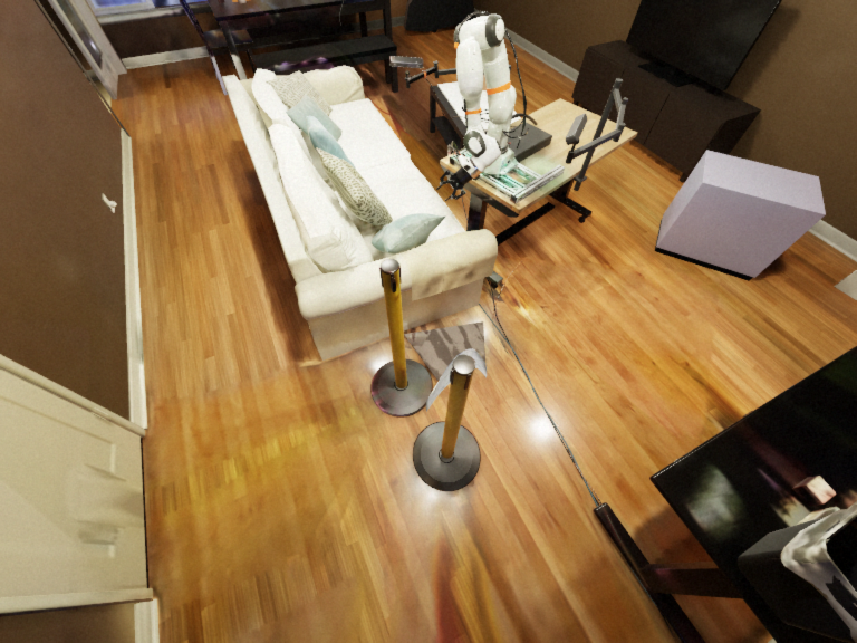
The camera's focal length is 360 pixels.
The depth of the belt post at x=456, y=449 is 1.89 m.
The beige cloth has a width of 0.28 m.
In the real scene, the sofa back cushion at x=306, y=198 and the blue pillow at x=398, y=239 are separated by 0.49 m, point to point.
